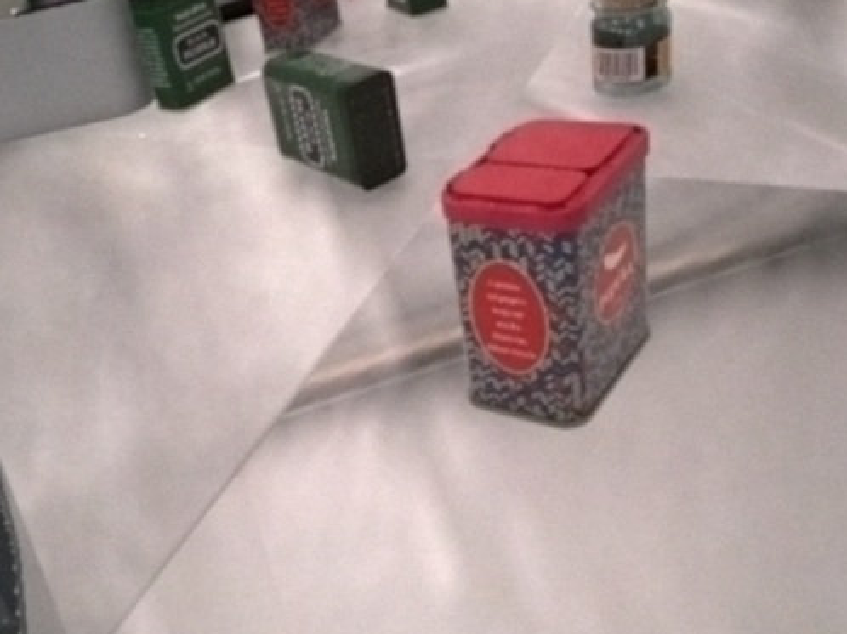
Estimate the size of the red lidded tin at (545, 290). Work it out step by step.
Real size ~ 10.2 cm
Edges: (544, 119), (547, 426)
Apparent size = sqrt((547 - 544)**2 + (426 - 119)**2) = 307 px
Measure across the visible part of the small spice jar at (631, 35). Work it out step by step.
Real size ~ 4.1 cm
Edges: (590, 35), (671, 35)
Apparent size = 671 - 590 = 81 px
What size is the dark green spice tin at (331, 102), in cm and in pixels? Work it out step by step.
Real size ~ 6.9 cm
Edges: (324, 54), (343, 181)
Apparent size = sqrt((343 - 324)**2 + (181 - 54)**2) = 128 px
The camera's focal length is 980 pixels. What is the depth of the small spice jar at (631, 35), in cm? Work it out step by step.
Distance from the camera = focal length * real size / apparent size = 980 * 4.1 / 81 = 49.6 cm
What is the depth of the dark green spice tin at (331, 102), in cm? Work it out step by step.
Distance from the camera = focal length * real size / apparent size = 980 * 6.9 / 128 = 52.8 cm
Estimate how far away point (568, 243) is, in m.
0.288
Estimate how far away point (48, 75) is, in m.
0.683
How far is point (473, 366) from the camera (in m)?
0.335
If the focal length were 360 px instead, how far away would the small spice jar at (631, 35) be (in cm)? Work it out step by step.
Distance from the camera = focal length * real size / apparent size = 360 * 4.1 / 81 = 18.2 cm
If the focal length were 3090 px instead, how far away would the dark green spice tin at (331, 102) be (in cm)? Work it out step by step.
Distance from the camera = focal length * real size / apparent size = 3090 * 6.9 / 128 = 166.6 cm
